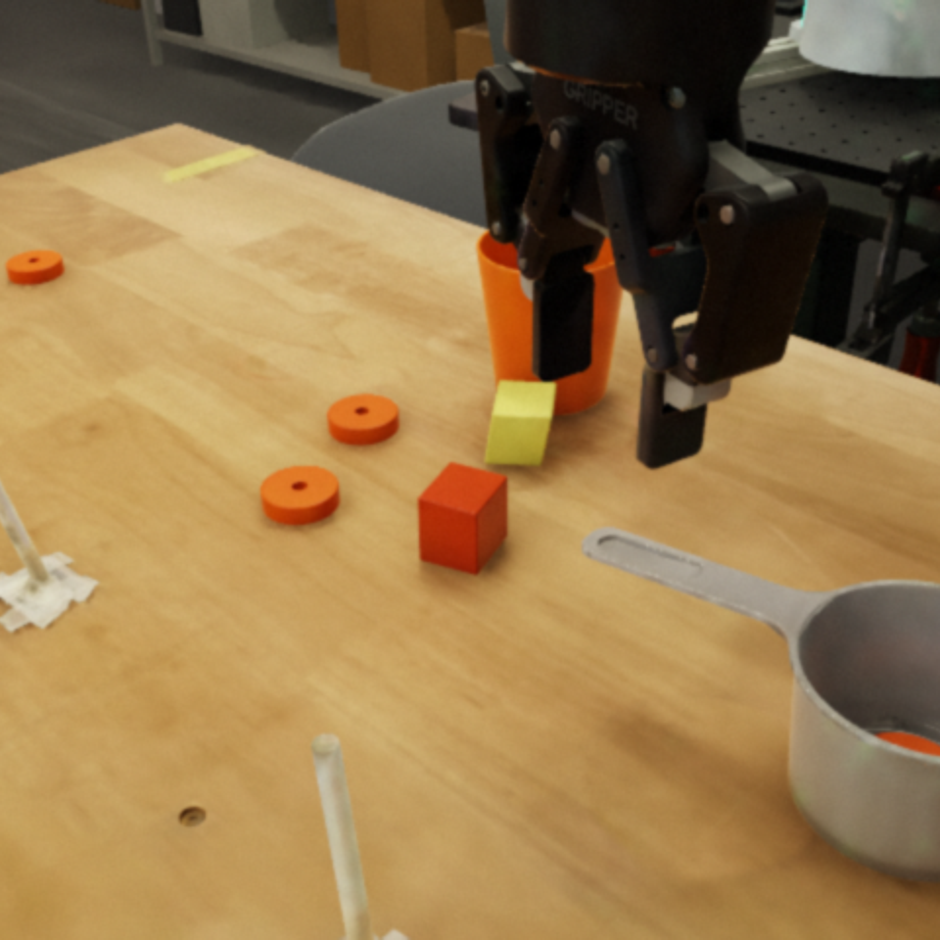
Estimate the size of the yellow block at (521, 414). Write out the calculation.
Physical size ≈ 4.2 cm
Endpoints: (514, 463), (527, 382)
Size in pixels = √((527 − 514)² + (463 − 382)²) = 82 px
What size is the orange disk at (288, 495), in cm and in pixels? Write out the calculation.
Physical size ≈ 3.7 cm
Endpoints: (260, 495), (340, 495)
Size in pixels = 340 − 260 = 80 px
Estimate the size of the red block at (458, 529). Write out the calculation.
Physical size ≈ 4.5 cm
Endpoints: (449, 567), (474, 468)
Size in pixels = √((474 − 449)² + (567 − 468)²) = 102 px
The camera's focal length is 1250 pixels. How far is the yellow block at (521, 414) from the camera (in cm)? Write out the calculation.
Distance = focal length × physical size / size in pixels = 1250 × 4.2 / 82 = 64.0 cm
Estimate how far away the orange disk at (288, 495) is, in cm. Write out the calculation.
Distance = focal length × physical size / size in pixels = 1250 × 3.7 / 80 = 57.8 cm
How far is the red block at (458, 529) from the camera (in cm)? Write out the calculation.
Distance = focal length × physical size / size in pixels = 1250 × 4.5 / 102 = 55.1 cm
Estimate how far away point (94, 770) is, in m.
0.451
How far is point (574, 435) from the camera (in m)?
0.631
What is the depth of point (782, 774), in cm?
43.4
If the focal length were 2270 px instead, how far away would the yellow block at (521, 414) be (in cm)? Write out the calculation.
Distance = focal length × physical size / size in pixels = 2270 × 4.2 / 82 = 116.3 cm
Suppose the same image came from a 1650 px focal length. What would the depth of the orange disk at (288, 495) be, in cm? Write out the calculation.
Distance = focal length × physical size / size in pixels = 1650 × 3.7 / 80 = 76.3 cm
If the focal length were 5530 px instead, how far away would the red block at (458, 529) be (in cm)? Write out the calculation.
Distance = focal length × physical size / size in pixels = 5530 × 4.5 / 102 = 244.0 cm
